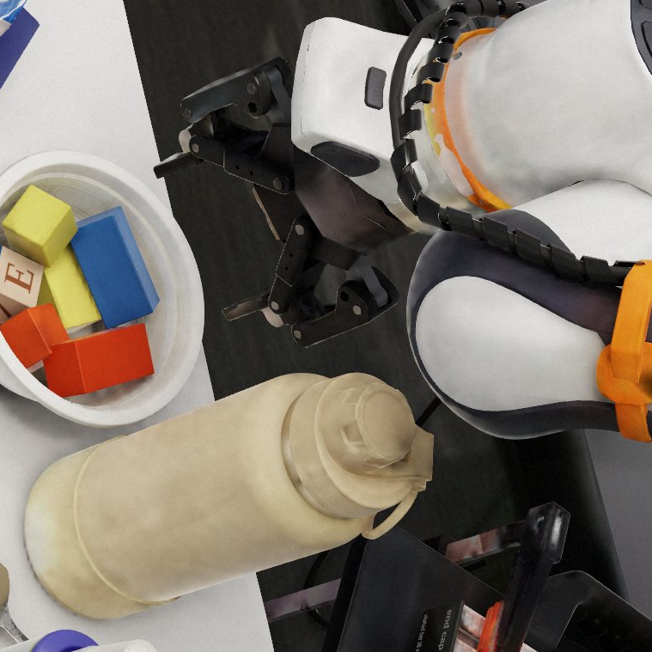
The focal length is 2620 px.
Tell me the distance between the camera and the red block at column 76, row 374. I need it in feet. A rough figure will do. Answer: 5
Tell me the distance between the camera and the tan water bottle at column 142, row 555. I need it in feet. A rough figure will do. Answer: 4
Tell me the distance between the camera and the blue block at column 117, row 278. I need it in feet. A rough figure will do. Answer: 5
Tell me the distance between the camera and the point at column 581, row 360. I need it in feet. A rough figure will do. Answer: 4
